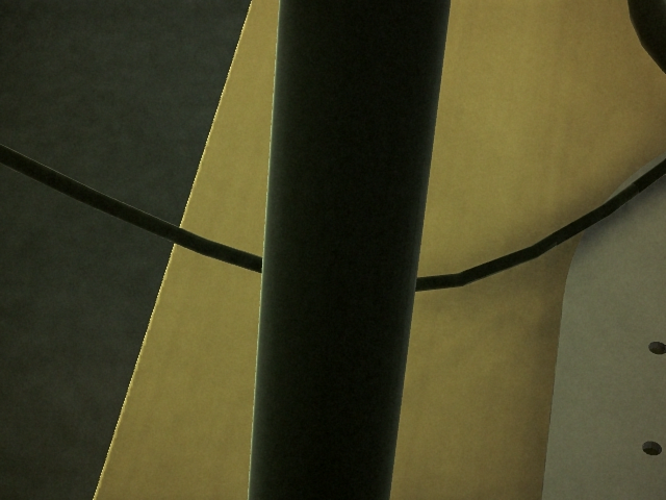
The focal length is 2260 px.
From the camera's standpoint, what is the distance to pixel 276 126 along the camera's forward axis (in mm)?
394

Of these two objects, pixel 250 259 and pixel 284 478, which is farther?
pixel 250 259

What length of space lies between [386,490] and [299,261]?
6.8 cm

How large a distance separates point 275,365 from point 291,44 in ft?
0.24

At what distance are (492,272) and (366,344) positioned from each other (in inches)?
7.84

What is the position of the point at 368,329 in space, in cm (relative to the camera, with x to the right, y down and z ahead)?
(0.7, 1.5, 41.3)

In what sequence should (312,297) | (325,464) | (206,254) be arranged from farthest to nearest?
1. (206,254)
2. (325,464)
3. (312,297)

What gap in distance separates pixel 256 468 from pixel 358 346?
4.6 centimetres

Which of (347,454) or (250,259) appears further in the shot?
(250,259)

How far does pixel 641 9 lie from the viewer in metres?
0.71

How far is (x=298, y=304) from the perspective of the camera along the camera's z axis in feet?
1.35

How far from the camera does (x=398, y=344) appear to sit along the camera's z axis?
0.42m

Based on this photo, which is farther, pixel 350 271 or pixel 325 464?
pixel 325 464

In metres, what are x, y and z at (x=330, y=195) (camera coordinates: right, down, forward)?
(0.000, -0.009, 0.392)

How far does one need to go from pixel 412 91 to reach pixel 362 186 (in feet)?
0.07

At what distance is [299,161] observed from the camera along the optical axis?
1.282ft

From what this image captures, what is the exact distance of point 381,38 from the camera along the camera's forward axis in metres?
0.37

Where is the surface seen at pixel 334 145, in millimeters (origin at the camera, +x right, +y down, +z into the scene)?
(0, -18, 385)

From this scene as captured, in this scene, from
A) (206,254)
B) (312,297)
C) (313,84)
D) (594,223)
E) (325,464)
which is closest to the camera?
(313,84)

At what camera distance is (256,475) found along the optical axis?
44.9 cm

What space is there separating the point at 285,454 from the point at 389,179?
0.07m

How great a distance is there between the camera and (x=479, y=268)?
1.994 feet

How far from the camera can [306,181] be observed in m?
0.39
